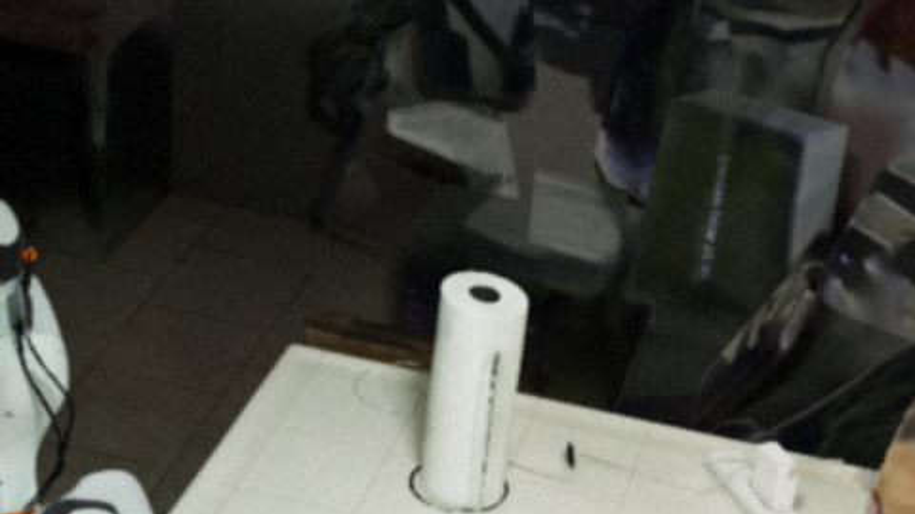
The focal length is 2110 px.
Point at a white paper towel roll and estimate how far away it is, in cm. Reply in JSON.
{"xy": [460, 364], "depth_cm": 252.9}
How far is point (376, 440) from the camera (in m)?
2.75
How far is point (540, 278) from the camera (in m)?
4.30
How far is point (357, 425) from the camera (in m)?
2.78
